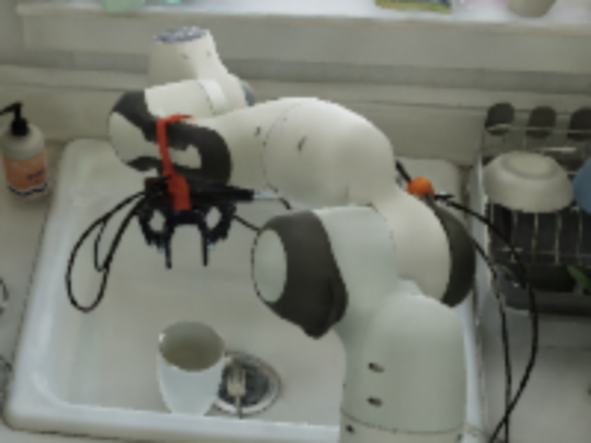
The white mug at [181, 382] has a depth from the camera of 5.3 ft.
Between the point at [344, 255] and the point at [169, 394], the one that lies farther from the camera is the point at [169, 394].
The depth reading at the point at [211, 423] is 4.9 ft.
